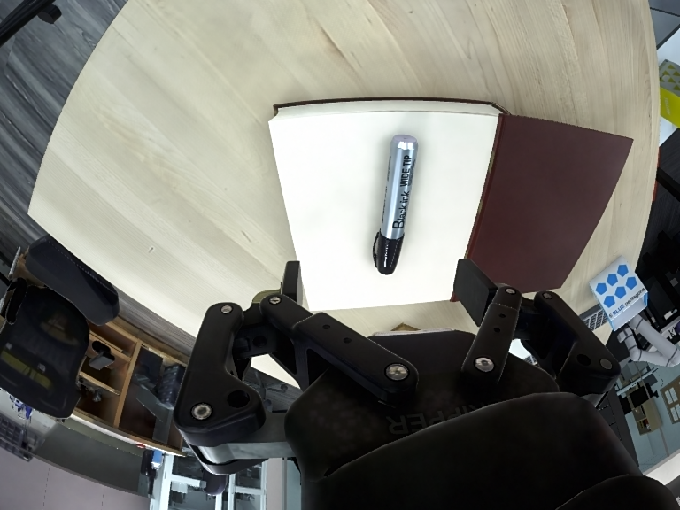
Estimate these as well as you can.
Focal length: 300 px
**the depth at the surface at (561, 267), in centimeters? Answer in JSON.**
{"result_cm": 32.5}

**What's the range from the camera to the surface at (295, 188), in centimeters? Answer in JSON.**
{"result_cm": 24.3}

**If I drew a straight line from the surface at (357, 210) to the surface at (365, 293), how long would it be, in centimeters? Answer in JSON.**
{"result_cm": 11.9}

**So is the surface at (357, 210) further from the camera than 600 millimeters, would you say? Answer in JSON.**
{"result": false}

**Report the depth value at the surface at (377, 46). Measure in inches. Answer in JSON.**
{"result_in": 7.6}

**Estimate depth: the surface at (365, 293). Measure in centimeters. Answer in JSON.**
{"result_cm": 34.4}

